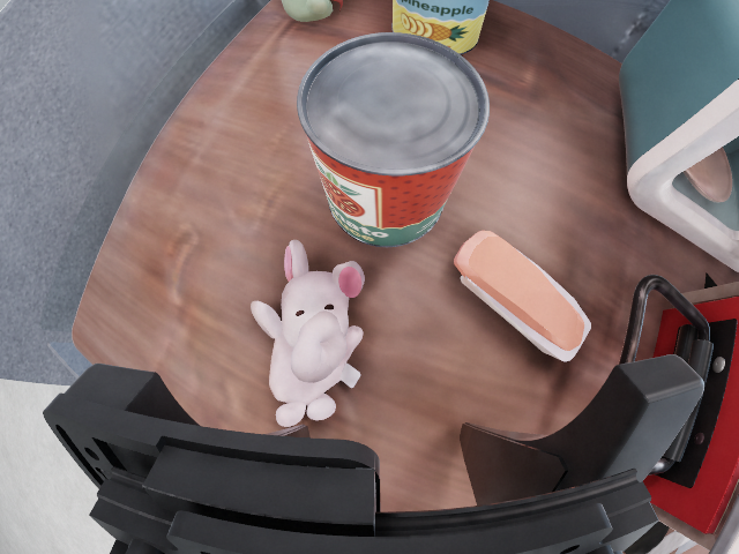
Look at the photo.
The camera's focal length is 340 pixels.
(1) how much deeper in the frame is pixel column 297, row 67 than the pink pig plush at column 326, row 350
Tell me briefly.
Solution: Looks like 62 mm.
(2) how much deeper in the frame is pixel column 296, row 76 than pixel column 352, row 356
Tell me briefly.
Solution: Looks like 31 mm.
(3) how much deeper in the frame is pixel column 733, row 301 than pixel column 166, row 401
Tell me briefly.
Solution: Looks like 45 mm.
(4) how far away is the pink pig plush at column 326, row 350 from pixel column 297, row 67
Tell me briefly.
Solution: Around 186 mm.
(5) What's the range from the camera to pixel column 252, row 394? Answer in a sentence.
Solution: It's about 160 mm away.
